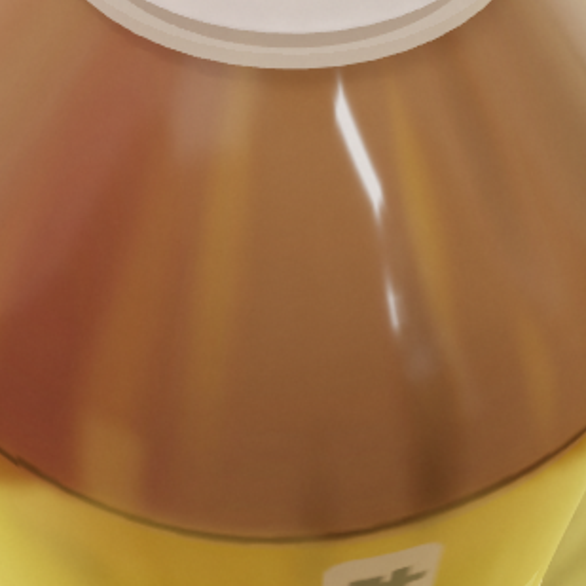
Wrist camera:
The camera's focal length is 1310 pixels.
1. I'd like to know the distance between the tea bottle at column 126, row 277 and the surface at column 33, row 531. Measure in centimeters.
3.0 cm
2. depth of the tea bottle at column 126, row 277
Measure in centimeters.
8.2 cm
3. Depth of the surface at column 363, row 167 from the viewer, in centimeters?
7.9 cm
4. Quick check: how far is the surface at column 410, row 262 from the surface at column 80, row 158, in centimeters?
2.2 cm
5. Give me the range from the camera to the surface at column 143, row 287. Measure in centimeters.
8.2 cm
6. How far away from the viewer does the surface at column 410, row 262 sit, in centimeters?
8.1 cm
